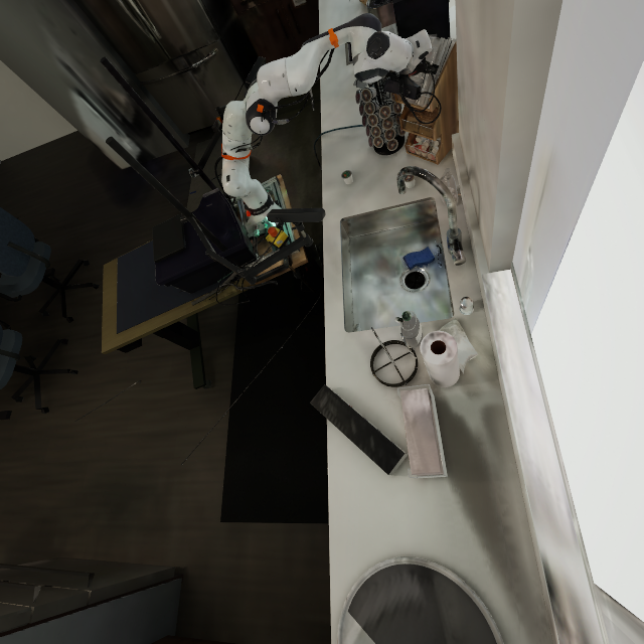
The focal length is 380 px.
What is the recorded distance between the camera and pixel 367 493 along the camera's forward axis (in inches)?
48.69

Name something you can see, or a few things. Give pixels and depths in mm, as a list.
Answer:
- long black box [393, 457]: 1189 mm
- bottle [411, 325]: 1205 mm
- blue sponge [424, 257]: 1652 mm
- paper towel roll [433, 346]: 1091 mm

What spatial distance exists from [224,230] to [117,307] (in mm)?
839

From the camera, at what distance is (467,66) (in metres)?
1.061

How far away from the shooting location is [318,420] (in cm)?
228.1

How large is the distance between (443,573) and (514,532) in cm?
23.1

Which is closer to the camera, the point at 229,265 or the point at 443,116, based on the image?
the point at 229,265

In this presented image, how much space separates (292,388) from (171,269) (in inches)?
41.83

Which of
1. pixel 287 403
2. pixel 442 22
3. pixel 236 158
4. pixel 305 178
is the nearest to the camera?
pixel 236 158

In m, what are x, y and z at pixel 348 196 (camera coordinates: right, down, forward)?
(0.122, -0.571, 1.733)

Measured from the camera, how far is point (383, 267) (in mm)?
1726

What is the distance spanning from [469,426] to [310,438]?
1230 mm

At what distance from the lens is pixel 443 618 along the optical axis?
40.71 inches

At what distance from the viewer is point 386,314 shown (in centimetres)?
163.3

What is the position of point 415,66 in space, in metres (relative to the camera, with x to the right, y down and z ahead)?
(0.299, -0.818, 1.219)

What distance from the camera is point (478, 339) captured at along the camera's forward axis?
4.268 ft

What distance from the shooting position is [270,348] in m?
2.585

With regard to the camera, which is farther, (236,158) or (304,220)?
(236,158)
